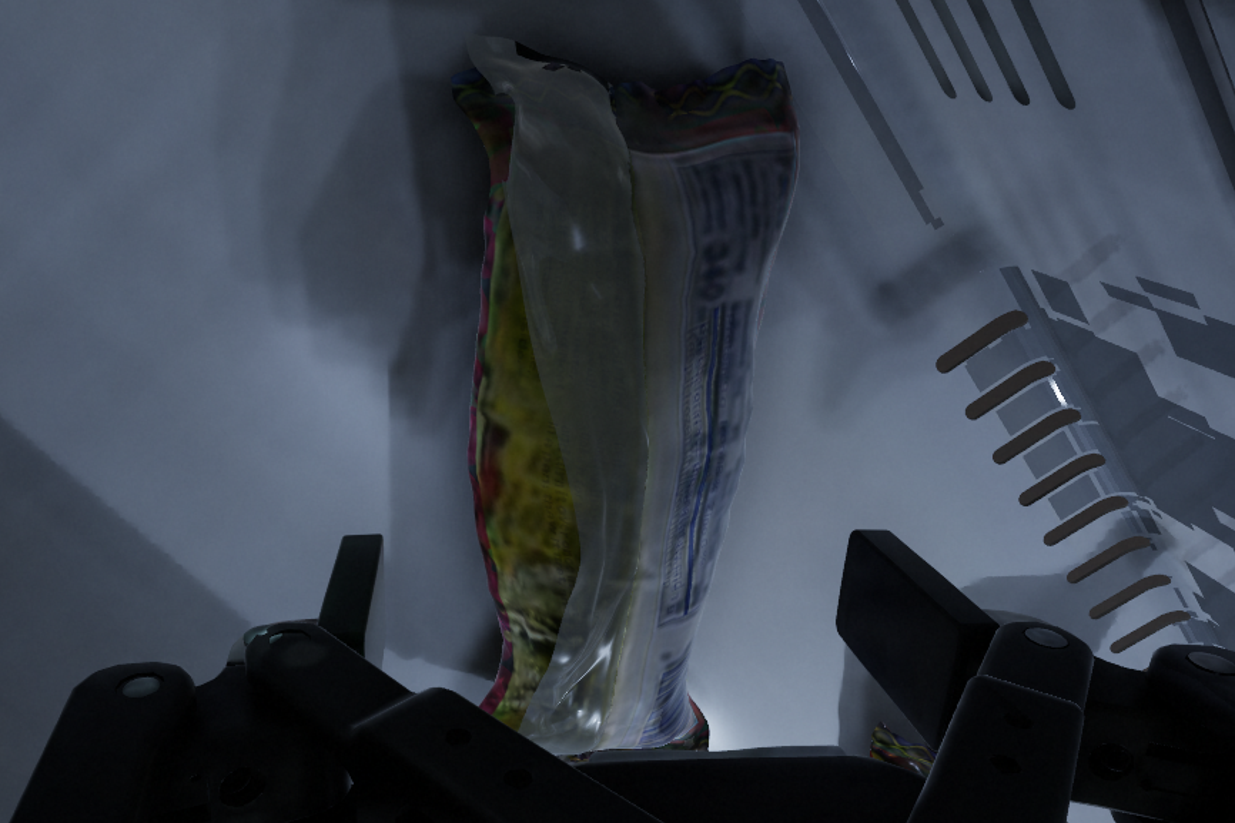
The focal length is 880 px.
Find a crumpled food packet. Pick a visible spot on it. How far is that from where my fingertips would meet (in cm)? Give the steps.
Where the fingertips would meet: at (602, 552), depth ≈ 17.5 cm
Crumpled food packet: at (623, 198), depth ≈ 14.9 cm
Forward = object depth − fingertip depth = 14.9 − 17.5 = -2.6 cm
Right of the fingertips ≈ 0.1 cm
Down from the fingertips ≈ -6.3 cm
Straight-line distance = √(forward² + right² + down²) = √((-2.6)² + 0.1² + (-6.3)²) = 6.8 cm
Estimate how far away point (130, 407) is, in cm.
19.5
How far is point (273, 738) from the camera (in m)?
0.108
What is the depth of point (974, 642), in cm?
12.8
